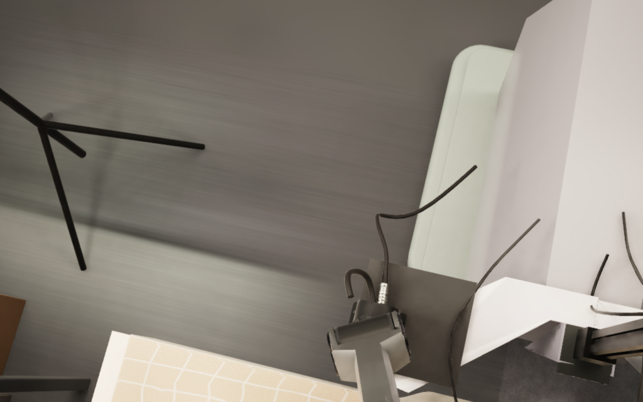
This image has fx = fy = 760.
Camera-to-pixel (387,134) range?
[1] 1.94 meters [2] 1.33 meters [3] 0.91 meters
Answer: 1
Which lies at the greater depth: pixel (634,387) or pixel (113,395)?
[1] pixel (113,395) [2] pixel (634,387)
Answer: 2
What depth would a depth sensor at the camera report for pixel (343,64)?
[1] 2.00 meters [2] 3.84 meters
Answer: 1
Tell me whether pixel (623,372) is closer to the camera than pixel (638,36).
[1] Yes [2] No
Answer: 2
